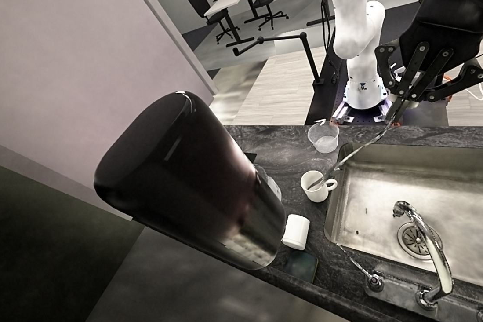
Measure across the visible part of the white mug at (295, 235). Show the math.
Real size: about 10.6 cm
Edge pixels: (292, 248), (300, 215)
Size in the image = sqrt((300 - 292)^2 + (248 - 215)^2) = 34 px
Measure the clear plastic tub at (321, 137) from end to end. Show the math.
Real size: about 12.6 cm
Edge pixels: (321, 152), (324, 121)
Size in the image = sqrt((324 - 321)^2 + (152 - 121)^2) = 31 px
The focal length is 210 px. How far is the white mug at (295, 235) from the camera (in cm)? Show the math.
Depth = focal length * real size / size in the image = 210 * 10.6 / 34 = 65.5 cm
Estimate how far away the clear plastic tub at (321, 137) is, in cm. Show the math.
Depth = focal length * real size / size in the image = 210 * 12.6 / 31 = 85.4 cm
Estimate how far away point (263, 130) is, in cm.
107.5
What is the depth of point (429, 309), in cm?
45.0
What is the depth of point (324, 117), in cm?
112.5
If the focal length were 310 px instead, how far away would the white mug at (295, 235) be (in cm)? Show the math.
Depth = focal length * real size / size in the image = 310 * 10.6 / 34 = 96.6 cm
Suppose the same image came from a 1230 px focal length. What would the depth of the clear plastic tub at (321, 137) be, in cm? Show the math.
Depth = focal length * real size / size in the image = 1230 * 12.6 / 31 = 499.9 cm
